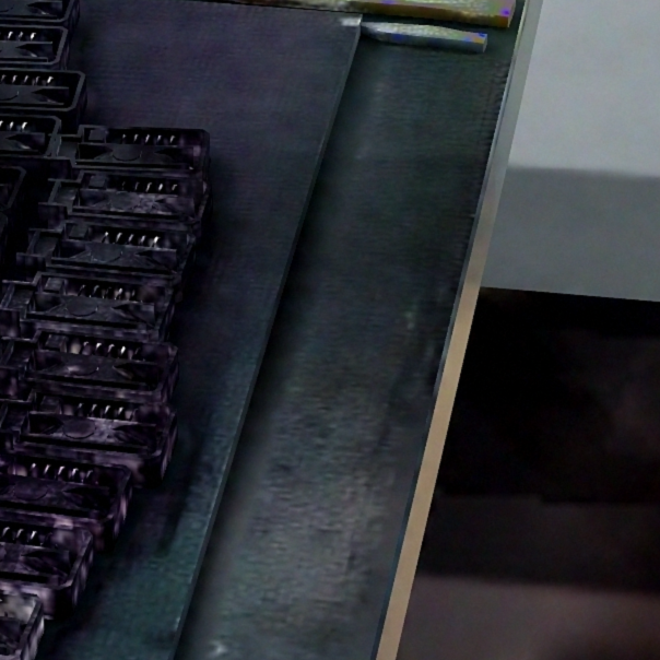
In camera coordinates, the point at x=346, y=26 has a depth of 687mm.
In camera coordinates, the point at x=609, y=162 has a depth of 2066mm.
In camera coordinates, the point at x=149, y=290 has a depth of 588mm.
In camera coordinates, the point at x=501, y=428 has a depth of 1162mm.
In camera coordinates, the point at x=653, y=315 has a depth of 1225mm.
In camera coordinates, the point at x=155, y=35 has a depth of 684mm.
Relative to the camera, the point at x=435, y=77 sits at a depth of 677mm.
